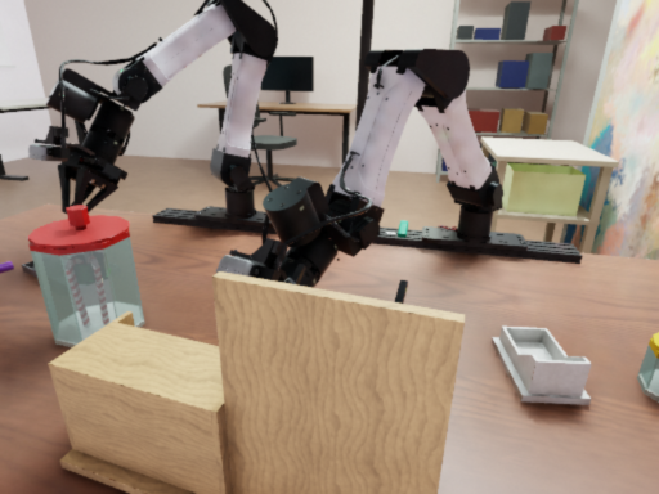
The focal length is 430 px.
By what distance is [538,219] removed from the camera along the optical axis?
1.920 meters

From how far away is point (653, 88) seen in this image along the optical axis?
1611 mm

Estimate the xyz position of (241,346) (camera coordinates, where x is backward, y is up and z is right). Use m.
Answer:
(-0.287, -0.067, -0.059)

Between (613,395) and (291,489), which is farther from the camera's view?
(613,395)

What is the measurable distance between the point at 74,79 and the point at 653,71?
192.8 centimetres

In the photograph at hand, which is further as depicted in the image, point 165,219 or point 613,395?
point 165,219

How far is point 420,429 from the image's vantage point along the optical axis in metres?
0.263

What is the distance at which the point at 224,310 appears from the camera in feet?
0.920

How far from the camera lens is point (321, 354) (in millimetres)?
267

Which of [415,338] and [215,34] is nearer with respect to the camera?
[415,338]

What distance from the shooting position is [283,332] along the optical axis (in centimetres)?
27.1

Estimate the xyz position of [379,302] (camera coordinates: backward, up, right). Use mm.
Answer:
(-246, -32, 29)

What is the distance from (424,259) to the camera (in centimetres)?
81.9

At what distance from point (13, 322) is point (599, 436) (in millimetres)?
733

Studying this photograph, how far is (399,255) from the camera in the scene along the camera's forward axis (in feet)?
2.739

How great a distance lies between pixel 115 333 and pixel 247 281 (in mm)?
199

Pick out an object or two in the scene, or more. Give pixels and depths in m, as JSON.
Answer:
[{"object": "red lid", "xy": [103, 230], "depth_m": 0.531}, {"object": "container", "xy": [524, 351], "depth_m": 0.534}]

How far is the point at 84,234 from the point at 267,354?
359 millimetres
